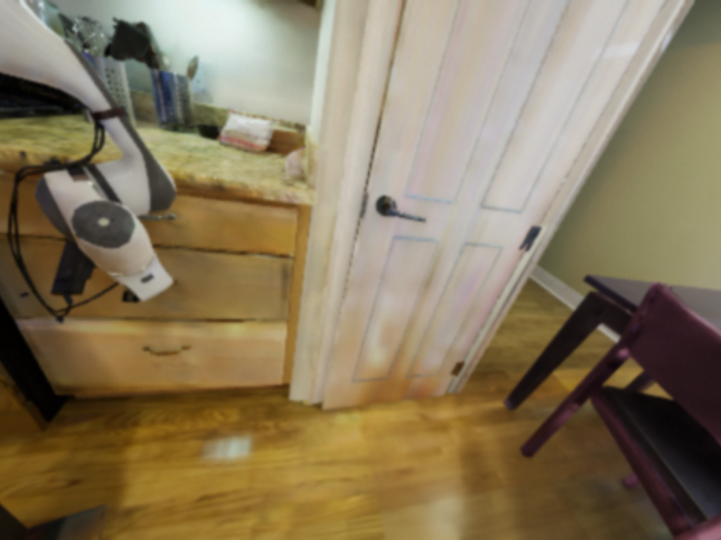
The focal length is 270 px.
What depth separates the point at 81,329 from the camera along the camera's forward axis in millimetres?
747

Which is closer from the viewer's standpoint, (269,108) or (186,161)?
(186,161)

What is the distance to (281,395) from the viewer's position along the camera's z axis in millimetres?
1148

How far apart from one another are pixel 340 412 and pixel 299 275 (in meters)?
0.673

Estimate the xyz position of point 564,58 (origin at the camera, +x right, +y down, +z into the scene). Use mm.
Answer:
(476, -494, 629)

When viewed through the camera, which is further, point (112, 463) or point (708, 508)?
point (112, 463)

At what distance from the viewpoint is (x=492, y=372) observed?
5.013 feet

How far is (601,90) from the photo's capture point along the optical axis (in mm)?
693

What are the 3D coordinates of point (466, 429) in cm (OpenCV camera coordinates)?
(47.2, 71.5, 119.2)

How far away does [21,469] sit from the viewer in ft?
2.576

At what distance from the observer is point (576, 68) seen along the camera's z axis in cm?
64.8

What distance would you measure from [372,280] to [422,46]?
1.891 feet

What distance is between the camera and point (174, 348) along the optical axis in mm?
845

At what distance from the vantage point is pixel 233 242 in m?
0.707

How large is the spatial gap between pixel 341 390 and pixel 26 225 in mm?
1024

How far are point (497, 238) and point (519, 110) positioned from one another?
0.361m

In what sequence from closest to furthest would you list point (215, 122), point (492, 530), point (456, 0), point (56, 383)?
point (456, 0), point (56, 383), point (492, 530), point (215, 122)
